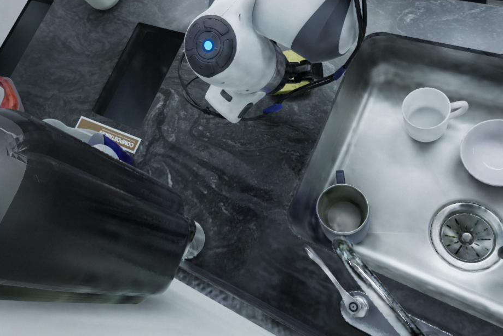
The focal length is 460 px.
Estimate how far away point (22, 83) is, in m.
1.14
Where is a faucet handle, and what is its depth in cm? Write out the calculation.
Position in the image: (352, 307)
Endpoints: (303, 244), (358, 312)
Apparent size = √((358 - 303)² + (312 - 244)²) = 87 px
Real size ≈ 11.6 cm
Depth = focal length · real size / apparent size = 460 · 11.6 / 87 = 61.3 cm
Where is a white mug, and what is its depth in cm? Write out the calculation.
Position in the image: (421, 112)
Endpoints: (407, 132), (445, 94)
Apparent size = √((445 - 407)² + (132 - 94)²) = 54 px
Real size ≈ 9.6 cm
Depth = focal length · real size / apparent size = 460 · 9.6 / 54 = 81.8 cm
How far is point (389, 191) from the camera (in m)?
0.86
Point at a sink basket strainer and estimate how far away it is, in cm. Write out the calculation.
Position in the image: (474, 239)
Endpoints: (451, 254), (484, 220)
Apparent size = √((484 - 451)² + (254 - 220)²) = 47 px
Real size ≈ 8.2 cm
Depth = focal length · real size / apparent size = 460 · 8.2 / 47 = 80.3 cm
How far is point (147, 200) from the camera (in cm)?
39.8
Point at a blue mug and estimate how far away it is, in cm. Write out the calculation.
Position in the image: (353, 212)
Endpoints: (322, 228), (362, 193)
Apparent size = √((362 - 322)² + (228 - 193)²) = 53 px
Real size ≈ 9.4 cm
Depth = focal length · real size / apparent size = 460 · 9.4 / 53 = 81.6 cm
